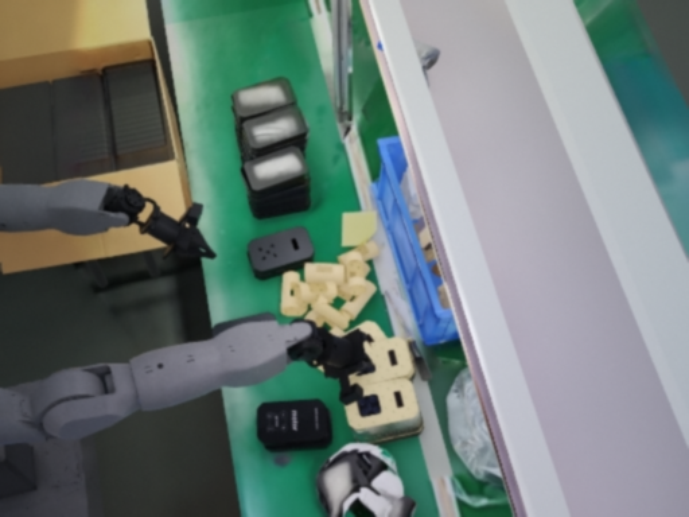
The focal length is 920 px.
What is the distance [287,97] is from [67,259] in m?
0.636

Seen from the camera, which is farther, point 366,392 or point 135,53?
point 135,53

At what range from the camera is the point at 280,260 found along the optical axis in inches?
84.07

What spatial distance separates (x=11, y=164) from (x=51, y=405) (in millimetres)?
901

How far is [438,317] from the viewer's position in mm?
1913

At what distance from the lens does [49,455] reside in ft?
8.113

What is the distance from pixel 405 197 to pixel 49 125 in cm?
92.4

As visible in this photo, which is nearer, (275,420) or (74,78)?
(275,420)

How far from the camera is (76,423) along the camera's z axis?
159.2cm

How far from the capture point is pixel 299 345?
170.0 cm

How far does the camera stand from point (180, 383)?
64.44 inches

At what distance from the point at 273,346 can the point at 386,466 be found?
14.99 inches

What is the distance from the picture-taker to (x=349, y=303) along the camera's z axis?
207.7 cm

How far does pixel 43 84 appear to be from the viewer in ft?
7.878

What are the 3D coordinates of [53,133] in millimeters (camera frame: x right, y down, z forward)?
(-735, -314, 2326)

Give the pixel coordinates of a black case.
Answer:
(292, 241)

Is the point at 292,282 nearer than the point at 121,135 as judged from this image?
Yes

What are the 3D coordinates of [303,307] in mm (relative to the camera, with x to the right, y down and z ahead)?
(-94, 113, 2112)
